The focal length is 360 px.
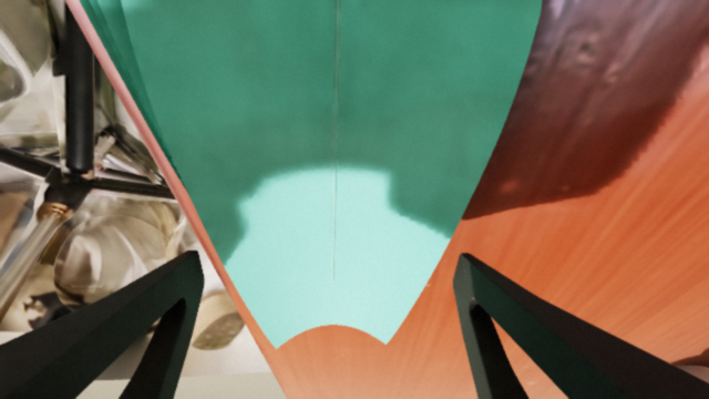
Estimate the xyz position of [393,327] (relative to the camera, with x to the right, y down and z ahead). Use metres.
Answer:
(0.017, 0.056, 0.158)

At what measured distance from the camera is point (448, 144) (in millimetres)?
91

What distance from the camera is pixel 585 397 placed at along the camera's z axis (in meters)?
0.062

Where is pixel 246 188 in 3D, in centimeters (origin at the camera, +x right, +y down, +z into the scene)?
(-3.0, -0.3, 9.9)

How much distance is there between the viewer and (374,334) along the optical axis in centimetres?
16.9

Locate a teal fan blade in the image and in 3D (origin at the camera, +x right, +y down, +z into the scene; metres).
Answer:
(117, 26), at (-0.041, -0.030, 0.062)

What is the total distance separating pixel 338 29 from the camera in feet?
0.243

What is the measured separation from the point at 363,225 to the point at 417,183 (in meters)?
0.027

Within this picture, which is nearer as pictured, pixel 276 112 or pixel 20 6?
pixel 276 112

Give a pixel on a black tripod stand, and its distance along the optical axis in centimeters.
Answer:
(80, 134), 41.8 centimeters

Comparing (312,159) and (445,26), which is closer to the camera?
(445,26)

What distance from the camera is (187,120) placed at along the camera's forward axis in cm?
7.8

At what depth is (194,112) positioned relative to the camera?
78 millimetres

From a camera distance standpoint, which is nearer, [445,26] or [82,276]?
[445,26]

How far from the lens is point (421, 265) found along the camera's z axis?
0.125 m

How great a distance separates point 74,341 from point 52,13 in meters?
0.422

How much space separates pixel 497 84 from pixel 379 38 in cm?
2.7

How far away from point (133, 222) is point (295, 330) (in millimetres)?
494

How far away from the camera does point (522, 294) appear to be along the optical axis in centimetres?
8.7
